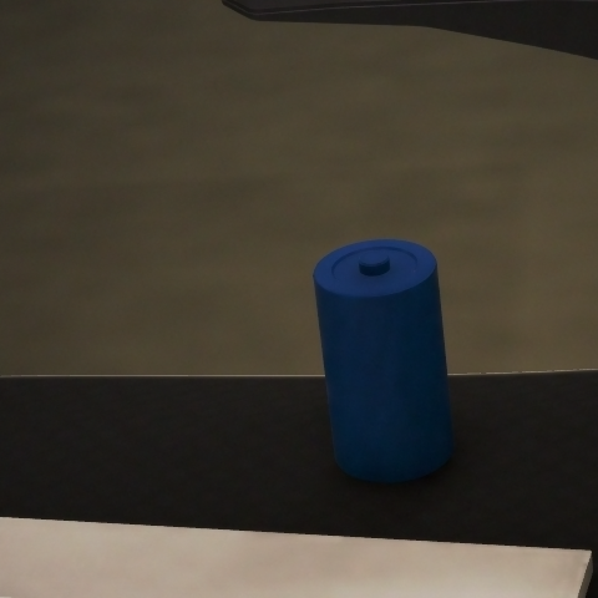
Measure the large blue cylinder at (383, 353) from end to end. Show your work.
Physical size ≈ 6.6 cm
Edge pixels: (371, 240), (398, 482)
Size in the image = √((398 − 371)² + (482 − 240)²) = 244 px
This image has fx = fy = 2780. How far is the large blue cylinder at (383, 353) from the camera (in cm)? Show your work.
Distance = focal length × physical size ÷ size in the image = 2780 × 6.6 ÷ 244 = 75.2 cm
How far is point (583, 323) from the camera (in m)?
2.36
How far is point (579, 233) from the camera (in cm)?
250.8
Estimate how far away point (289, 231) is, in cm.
256.5
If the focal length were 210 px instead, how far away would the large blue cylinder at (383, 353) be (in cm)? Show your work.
Distance = focal length × physical size ÷ size in the image = 210 × 6.6 ÷ 244 = 5.7 cm
